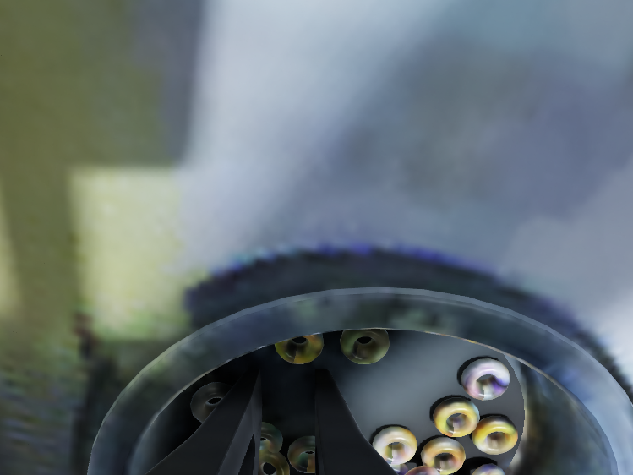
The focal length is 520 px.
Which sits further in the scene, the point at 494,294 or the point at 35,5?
the point at 494,294

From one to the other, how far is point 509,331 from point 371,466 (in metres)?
0.032

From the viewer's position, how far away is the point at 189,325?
9.3cm

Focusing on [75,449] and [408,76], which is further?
[75,449]

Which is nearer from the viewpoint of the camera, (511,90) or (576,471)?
(511,90)

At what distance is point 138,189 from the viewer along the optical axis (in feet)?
0.264

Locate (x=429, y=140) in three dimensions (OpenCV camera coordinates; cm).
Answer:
(1.7, -1.5, 7.7)

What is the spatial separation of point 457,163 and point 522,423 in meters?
0.085

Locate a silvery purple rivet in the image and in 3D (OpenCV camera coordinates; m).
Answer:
[479,388], at (0.039, 0.036, 0.124)

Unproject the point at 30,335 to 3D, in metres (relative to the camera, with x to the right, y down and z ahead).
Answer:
(-0.051, 0.018, 0.094)

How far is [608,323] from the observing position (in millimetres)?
92

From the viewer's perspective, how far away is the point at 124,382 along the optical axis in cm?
9.9

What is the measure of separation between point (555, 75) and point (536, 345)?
4.5 centimetres

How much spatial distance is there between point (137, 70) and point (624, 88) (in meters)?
0.069

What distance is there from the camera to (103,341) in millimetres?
94

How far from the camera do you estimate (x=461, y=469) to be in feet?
0.461

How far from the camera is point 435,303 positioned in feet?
0.282

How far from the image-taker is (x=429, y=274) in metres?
0.087
